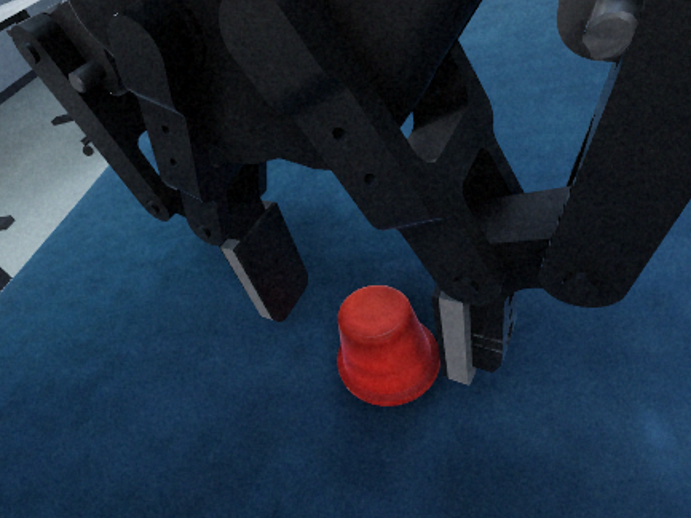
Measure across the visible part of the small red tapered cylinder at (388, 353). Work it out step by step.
Physical size ≈ 3.6 cm
Endpoints: (388, 287), (388, 406)
Apparent size = 406 - 287 = 119 px
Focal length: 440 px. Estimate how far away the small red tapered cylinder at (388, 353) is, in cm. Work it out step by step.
Depth = focal length × physical size / apparent size = 440 × 3.6 / 119 = 13.3 cm
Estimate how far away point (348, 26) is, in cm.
6.0
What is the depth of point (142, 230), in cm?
25.7
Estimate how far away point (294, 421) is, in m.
0.142
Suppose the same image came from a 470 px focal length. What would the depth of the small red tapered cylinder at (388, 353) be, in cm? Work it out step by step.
Depth = focal length × physical size / apparent size = 470 × 3.6 / 119 = 14.2 cm
